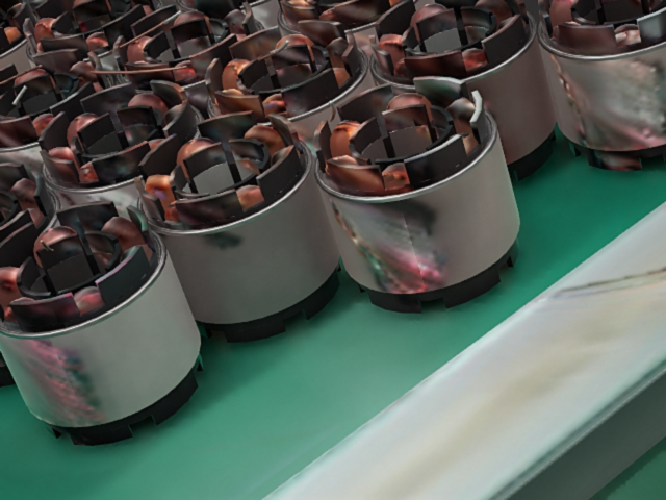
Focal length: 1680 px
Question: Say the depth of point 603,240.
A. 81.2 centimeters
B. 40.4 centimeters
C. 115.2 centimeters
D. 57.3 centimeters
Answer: B.

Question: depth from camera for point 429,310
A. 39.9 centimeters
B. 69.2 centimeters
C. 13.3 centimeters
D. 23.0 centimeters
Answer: A.

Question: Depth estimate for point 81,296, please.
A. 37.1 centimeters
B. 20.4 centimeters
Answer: A.

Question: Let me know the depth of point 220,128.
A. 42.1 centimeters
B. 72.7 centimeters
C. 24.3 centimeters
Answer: A.

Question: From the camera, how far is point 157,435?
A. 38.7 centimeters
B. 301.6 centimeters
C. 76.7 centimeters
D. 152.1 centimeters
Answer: A.

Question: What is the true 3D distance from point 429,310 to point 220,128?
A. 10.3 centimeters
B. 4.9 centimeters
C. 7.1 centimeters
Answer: C.

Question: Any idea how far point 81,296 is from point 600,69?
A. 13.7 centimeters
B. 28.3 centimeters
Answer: A.

